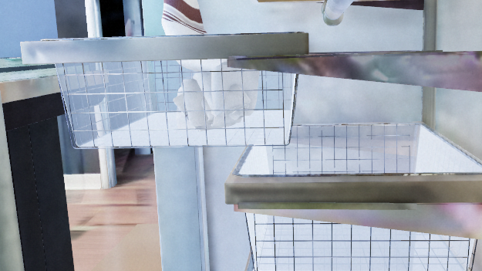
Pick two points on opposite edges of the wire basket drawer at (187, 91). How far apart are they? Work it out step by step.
Physical span ≈ 38.7 cm
Edge pixels: (61, 95), (297, 88)
Apparent span = √((297 − 61)² + (95 − 88)²) = 236 px
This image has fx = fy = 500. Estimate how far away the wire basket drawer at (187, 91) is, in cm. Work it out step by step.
Distance = focal length × physical span / apparent span = 500 × 38.7 / 236 = 82.0 cm
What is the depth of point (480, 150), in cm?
98.2
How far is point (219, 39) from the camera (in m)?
0.734
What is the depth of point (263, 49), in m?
0.733
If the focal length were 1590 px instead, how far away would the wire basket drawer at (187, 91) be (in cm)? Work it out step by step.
Distance = focal length × physical span / apparent span = 1590 × 38.7 / 236 = 260.7 cm
